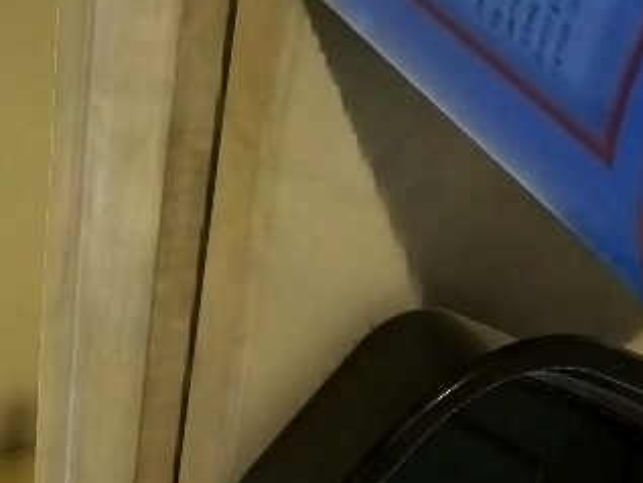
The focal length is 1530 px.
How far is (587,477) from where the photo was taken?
1.213ft

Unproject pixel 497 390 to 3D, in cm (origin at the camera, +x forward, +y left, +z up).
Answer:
(33.6, -3.9, -3.3)

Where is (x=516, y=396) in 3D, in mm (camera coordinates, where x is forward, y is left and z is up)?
(340, -43, -35)

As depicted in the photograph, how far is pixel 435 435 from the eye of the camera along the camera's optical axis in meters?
0.331

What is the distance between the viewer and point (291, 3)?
258 mm

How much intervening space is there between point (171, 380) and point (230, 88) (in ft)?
0.284

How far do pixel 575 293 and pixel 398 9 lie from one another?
0.135m

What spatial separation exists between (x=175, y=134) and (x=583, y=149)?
5.63 inches

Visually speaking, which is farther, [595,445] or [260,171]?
[595,445]

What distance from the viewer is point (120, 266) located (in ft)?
1.031

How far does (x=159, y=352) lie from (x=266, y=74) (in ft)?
0.298

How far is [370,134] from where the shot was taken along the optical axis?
281 mm

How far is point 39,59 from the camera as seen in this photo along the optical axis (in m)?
0.451

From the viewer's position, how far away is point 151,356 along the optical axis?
336 millimetres

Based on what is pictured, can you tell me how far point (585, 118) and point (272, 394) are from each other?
0.143 m

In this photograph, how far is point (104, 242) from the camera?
30.9 centimetres

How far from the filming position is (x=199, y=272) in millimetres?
330

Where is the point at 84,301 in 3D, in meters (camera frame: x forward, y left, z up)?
(0.315, 0.049, -0.012)

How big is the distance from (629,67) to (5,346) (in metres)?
0.364
